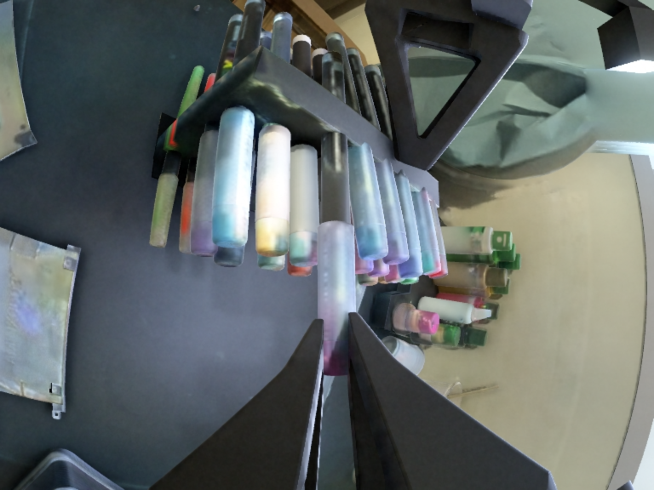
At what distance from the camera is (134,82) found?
0.153m

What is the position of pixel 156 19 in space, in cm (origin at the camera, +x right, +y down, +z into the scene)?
(-12.4, -16.4, 15.4)

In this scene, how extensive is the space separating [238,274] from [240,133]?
14.1cm

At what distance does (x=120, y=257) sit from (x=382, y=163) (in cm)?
16.0

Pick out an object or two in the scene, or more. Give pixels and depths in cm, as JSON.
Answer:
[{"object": "paint marker", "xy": [330, 259], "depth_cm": 9.8}, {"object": "paint bottle", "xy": [473, 280], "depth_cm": 36.8}, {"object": "green pen", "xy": [160, 236], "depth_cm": 13.8}]

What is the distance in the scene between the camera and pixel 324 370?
89 millimetres

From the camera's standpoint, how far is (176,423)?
0.177 metres

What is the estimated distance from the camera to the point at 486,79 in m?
0.096

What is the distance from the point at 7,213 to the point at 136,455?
0.590 ft

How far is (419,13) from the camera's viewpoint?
92mm

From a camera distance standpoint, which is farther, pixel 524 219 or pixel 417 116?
pixel 417 116

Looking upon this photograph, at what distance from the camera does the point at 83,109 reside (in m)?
0.131

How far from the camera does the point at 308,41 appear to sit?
5.91 inches

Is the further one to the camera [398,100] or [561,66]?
[561,66]

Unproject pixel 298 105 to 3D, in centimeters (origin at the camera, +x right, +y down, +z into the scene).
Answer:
(-1.0, -4.9, 10.0)

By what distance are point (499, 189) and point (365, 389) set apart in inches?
19.86

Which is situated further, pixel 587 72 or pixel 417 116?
pixel 417 116

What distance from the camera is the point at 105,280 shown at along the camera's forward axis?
14.9cm
